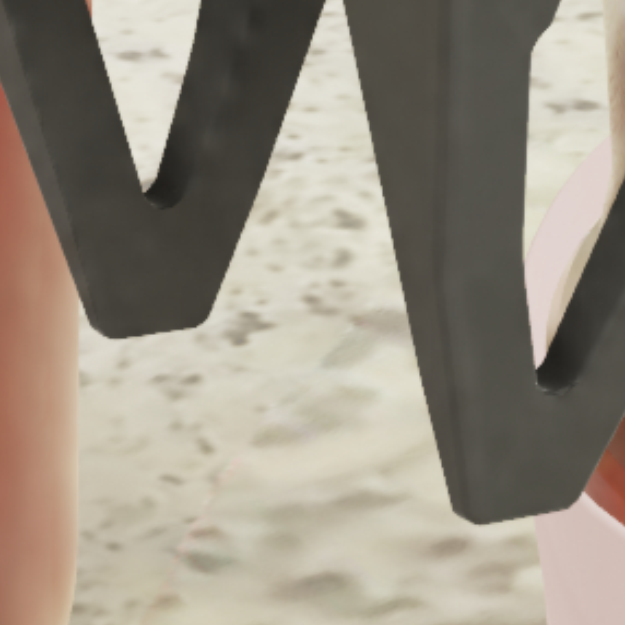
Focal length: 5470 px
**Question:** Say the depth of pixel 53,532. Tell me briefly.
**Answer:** 0.741 m.

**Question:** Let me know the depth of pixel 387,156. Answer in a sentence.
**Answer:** Its depth is about 0.533 m.

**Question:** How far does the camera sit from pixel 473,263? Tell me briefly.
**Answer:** Estimated at 0.537 m.

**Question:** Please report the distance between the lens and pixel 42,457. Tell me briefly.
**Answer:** Looks like 0.729 m.

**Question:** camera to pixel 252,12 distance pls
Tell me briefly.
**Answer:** Depth: 0.606 m.

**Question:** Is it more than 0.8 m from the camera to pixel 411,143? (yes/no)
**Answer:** no

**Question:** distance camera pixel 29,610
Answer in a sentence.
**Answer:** It's about 0.733 m away.

